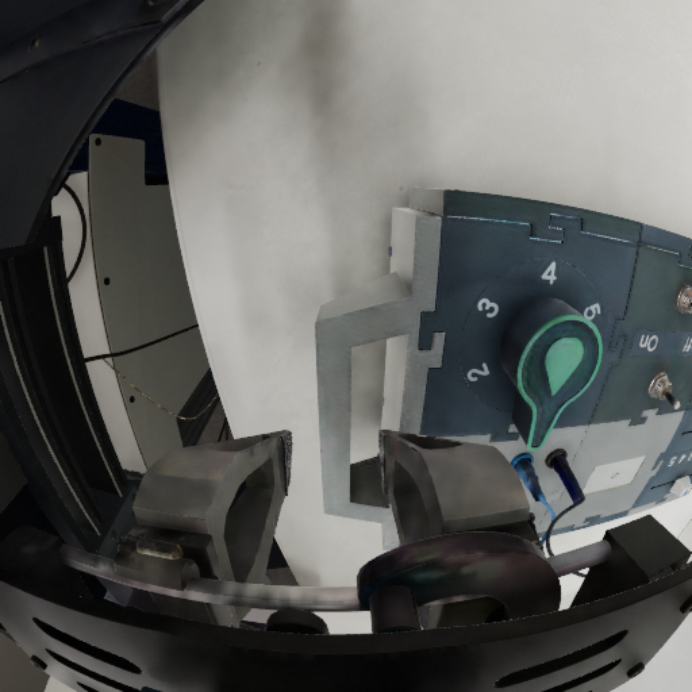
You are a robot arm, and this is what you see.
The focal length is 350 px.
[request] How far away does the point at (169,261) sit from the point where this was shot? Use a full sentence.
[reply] The depth of the point at (169,261) is 42.7 centimetres.
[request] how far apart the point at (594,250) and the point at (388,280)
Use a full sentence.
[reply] The direct distance between the point at (594,250) and the point at (388,280) works out to 9.6 centimetres.
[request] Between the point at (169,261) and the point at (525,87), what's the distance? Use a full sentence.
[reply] The point at (169,261) and the point at (525,87) are 44.5 centimetres apart.
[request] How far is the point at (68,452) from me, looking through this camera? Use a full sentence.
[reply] The distance between the camera and the point at (68,452) comes out to 21.0 centimetres.
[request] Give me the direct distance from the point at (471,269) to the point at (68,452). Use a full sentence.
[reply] The distance separating the point at (471,269) and the point at (68,452) is roughly 30.4 centimetres.
